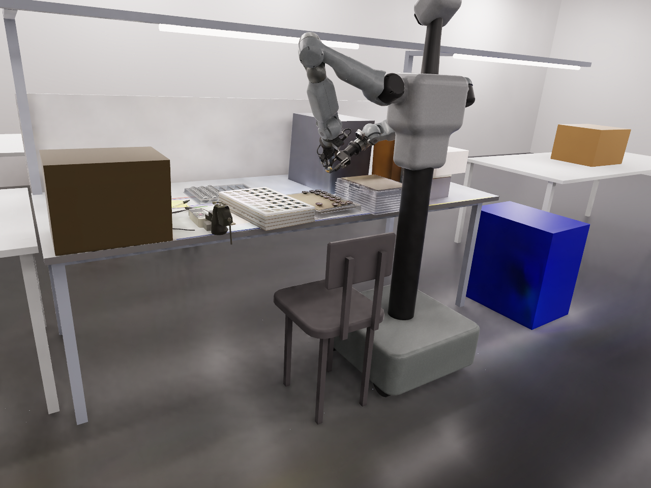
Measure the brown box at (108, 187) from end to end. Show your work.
Physical size: about 37.8 cm
Edges: (103, 148), (116, 248)
Apparent size = sqrt((116 - 103)^2 + (248 - 148)^2) = 101 px
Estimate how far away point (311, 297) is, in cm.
197.8
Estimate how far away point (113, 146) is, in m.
2.325
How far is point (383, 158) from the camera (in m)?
2.548
